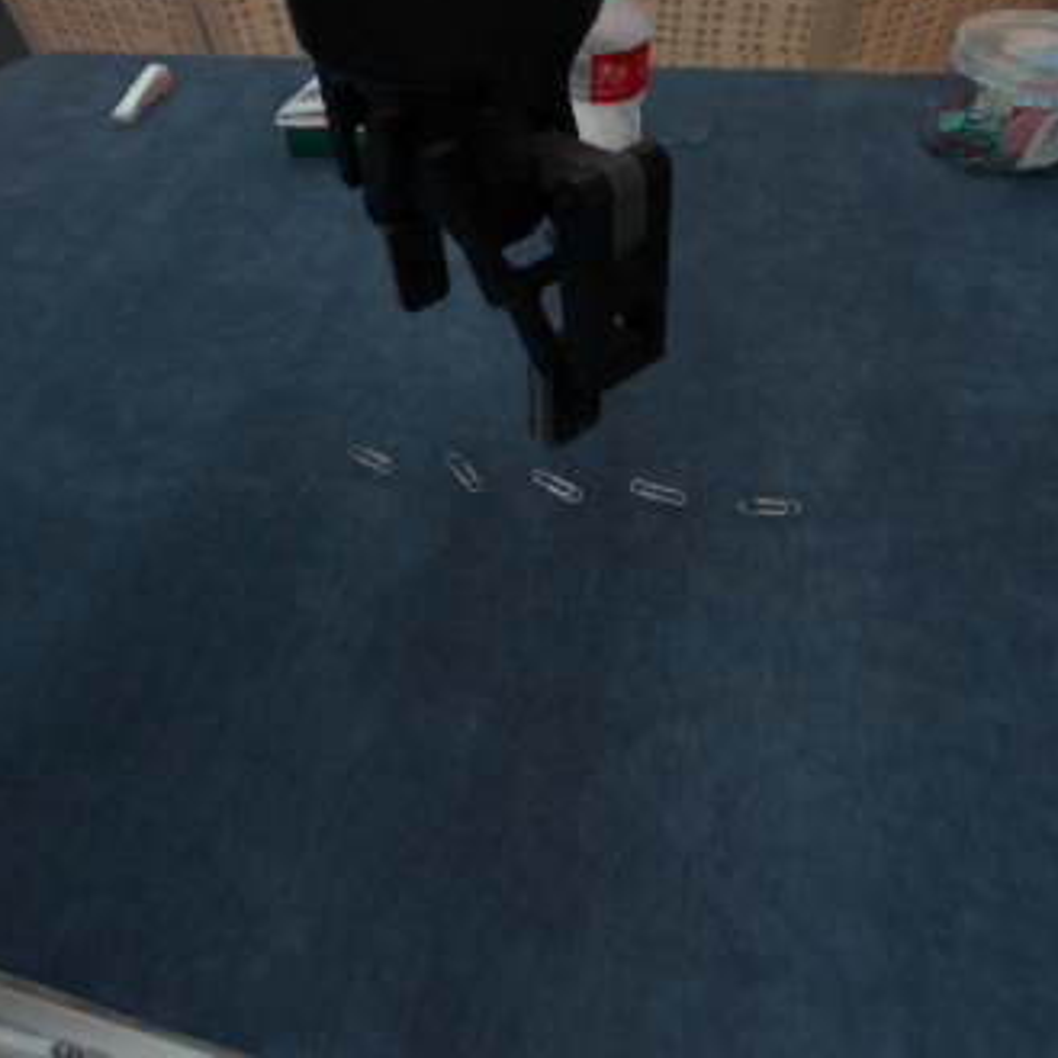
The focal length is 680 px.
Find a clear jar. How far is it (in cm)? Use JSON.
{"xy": [1001, 143], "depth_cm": 46.9}
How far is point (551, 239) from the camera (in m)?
0.158
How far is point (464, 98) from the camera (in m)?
0.160
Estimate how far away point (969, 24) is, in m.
0.479
